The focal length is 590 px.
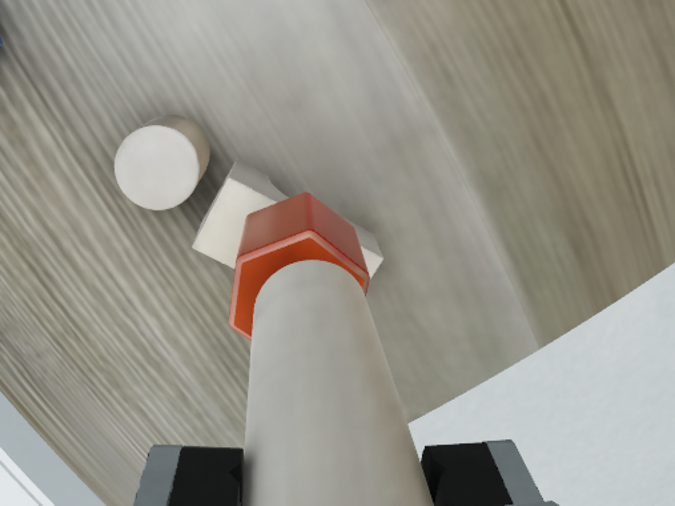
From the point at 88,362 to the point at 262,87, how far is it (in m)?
0.140

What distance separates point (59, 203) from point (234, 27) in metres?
0.097

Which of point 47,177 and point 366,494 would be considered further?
point 47,177

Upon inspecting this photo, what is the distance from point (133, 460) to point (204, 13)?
20.3 centimetres

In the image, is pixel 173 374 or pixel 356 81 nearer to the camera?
pixel 356 81

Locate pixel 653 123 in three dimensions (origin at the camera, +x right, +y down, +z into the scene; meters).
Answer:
(0.135, -0.056, 0.225)

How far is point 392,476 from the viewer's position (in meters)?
0.076

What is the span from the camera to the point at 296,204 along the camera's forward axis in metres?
0.184

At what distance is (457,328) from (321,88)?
0.115m

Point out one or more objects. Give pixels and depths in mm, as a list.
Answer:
- short wooden cylinder (183, 155): 186 mm
- tall wooden cylinder (320, 402): 89 mm

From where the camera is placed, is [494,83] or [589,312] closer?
[494,83]

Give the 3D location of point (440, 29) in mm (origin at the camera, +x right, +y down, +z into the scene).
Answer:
(39, -82, 206)

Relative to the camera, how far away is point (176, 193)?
19.0cm

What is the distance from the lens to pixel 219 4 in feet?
0.645

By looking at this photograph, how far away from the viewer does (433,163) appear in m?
0.224

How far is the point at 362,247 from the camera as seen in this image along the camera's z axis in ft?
0.671

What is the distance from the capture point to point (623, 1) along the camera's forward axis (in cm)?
20.7

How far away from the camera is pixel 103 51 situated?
198mm
